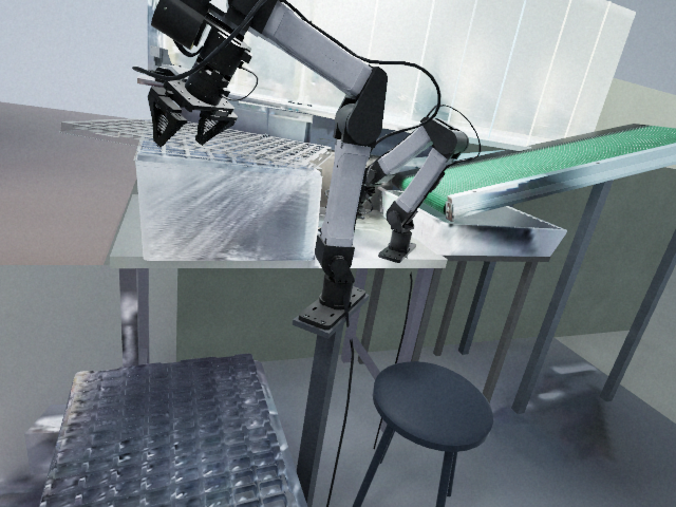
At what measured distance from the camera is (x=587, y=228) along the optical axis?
149.0 centimetres

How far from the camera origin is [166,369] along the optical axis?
1060 millimetres

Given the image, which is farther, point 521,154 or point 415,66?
point 521,154

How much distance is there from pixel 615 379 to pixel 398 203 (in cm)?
156.4

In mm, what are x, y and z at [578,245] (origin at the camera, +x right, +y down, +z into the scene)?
(915, -30, 1524)

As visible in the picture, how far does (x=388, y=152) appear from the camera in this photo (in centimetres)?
122.3

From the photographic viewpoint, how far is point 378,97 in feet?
2.269

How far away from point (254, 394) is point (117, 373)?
0.332 metres

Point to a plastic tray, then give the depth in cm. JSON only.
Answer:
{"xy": [279, 155], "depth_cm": 93.2}

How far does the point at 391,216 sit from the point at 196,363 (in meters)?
0.674

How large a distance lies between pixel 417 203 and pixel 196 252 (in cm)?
62.4

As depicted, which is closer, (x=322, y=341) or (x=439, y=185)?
(x=322, y=341)

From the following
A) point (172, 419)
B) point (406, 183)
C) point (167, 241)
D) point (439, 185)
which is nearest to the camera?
point (172, 419)

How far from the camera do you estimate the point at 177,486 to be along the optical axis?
2.489 feet

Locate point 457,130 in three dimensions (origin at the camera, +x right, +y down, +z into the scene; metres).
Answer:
(0.334, -0.342, 1.128)

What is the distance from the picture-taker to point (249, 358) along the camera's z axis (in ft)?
3.711

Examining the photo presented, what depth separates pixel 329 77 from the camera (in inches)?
27.00

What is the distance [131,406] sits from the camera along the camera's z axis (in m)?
0.919
